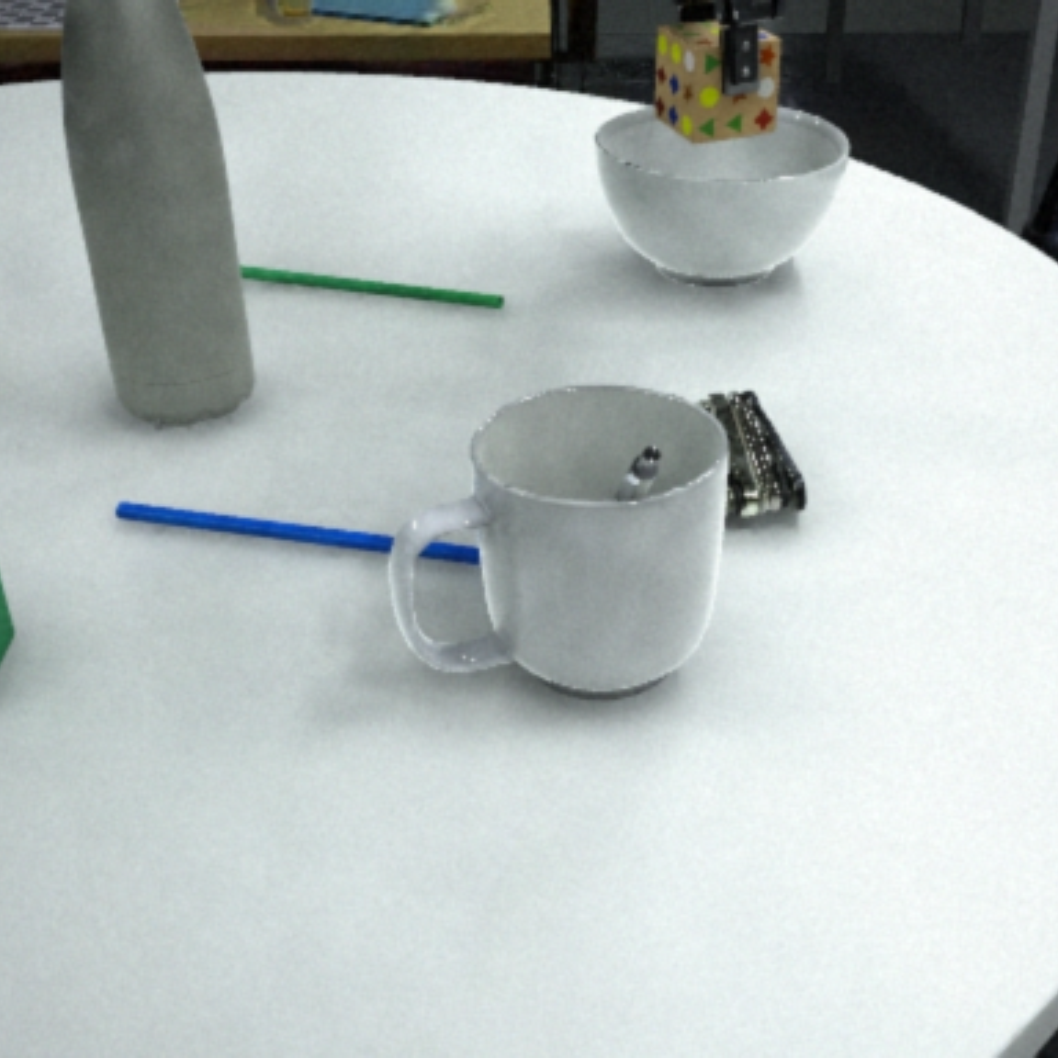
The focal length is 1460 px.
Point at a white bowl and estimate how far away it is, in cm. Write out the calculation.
Pixel: (706, 202)
Edges: (603, 196), (837, 196)
Apparent size = 837 − 603 = 234 px
Real size ≈ 13.7 cm
Depth = focal length × real size / apparent size = 1460 × 13.7 / 234 = 85.5 cm
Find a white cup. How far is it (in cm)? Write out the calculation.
Pixel: (557, 469)
Edges: (430, 507), (718, 564)
Apparent size = √((718 − 430)² + (564 − 507)²) = 294 px
Real size ≈ 10.5 cm
Depth = focal length × real size / apparent size = 1460 × 10.5 / 294 = 52.1 cm
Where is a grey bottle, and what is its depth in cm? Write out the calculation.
Pixel: (161, 147)
Edges: (80, 221), (231, 196)
Apparent size = √((231 − 80)² + (221 − 196)²) = 153 px
Real size ≈ 6.9 cm
Depth = focal length × real size / apparent size = 1460 × 6.9 / 153 = 65.8 cm
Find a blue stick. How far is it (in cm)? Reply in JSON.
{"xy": [318, 538], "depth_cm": 63.6}
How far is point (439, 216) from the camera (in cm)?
98.8
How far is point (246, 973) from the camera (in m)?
0.439
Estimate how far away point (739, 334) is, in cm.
83.0
